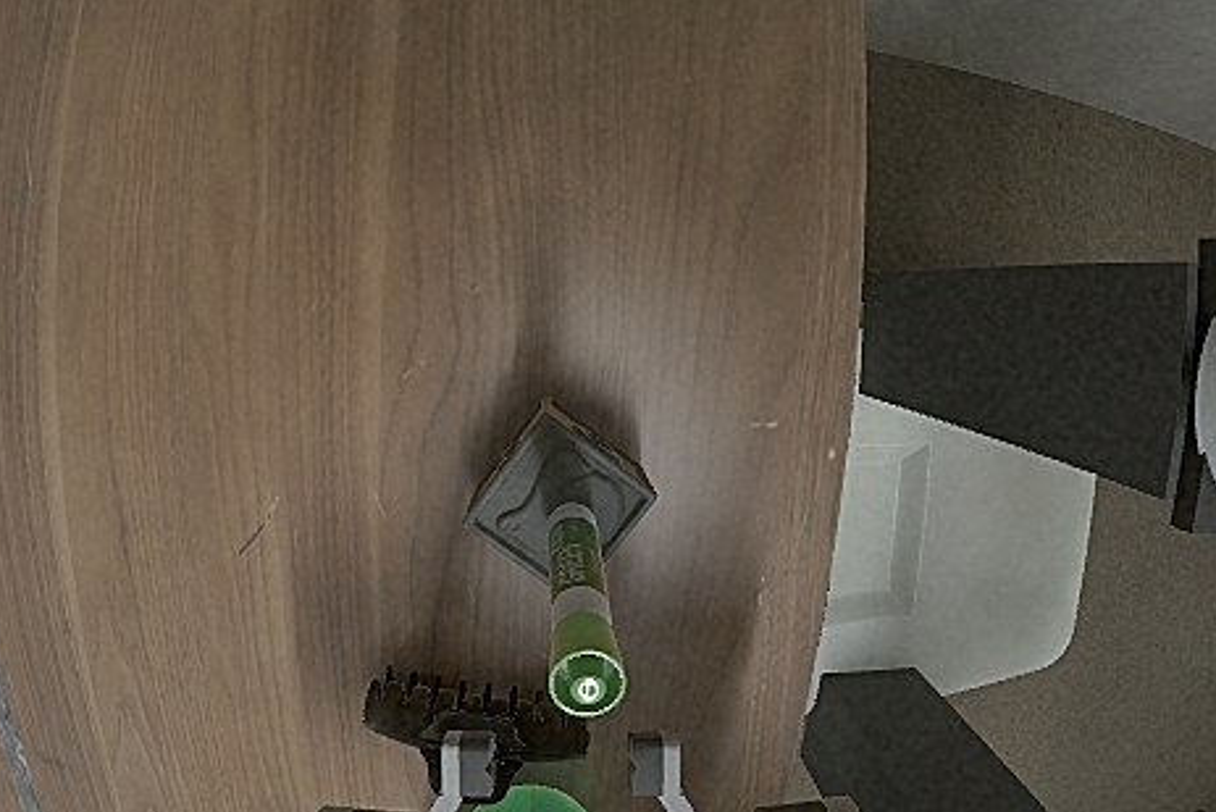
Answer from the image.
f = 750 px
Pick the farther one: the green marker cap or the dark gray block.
dark gray block
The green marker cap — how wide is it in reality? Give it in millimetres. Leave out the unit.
16
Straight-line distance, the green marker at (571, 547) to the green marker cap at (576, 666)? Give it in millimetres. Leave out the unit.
69
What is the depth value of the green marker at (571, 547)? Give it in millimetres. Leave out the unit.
229
